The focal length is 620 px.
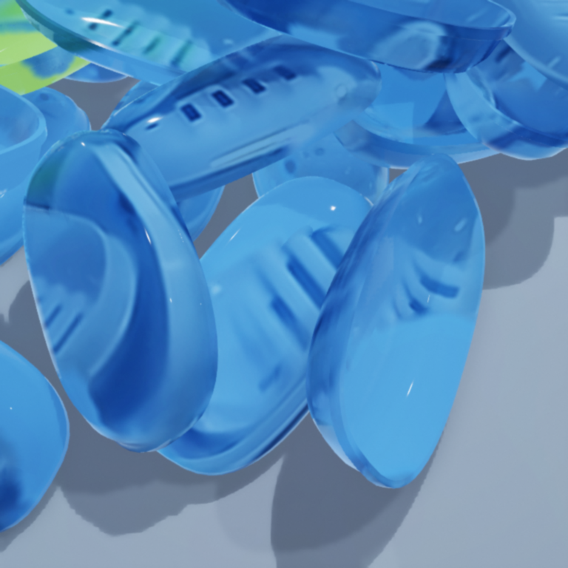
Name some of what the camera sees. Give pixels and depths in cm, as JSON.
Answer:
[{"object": "blue soap dish", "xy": [420, 258], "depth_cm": 22.5}]

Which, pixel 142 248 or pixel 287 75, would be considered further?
pixel 287 75

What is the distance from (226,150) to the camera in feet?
0.68

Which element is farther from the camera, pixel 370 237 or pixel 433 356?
pixel 433 356

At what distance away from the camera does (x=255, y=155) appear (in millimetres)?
212

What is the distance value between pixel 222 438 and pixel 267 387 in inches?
0.74

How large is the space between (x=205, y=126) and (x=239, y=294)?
0.06 meters

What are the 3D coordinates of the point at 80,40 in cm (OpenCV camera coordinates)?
(-7.8, -9.3, 23.7)

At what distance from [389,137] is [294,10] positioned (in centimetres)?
7.3

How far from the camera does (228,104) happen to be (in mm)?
209

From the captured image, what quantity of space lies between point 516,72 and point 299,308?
170 millimetres

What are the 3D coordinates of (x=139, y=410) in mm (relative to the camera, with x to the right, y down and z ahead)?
(-38, 34, 165)

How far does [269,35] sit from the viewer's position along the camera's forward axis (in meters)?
0.28

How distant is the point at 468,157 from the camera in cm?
24.5

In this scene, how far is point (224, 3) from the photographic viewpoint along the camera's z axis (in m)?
0.22

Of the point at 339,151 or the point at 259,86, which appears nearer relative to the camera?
the point at 259,86

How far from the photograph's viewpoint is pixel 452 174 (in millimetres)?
216

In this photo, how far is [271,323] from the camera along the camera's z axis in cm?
18.6
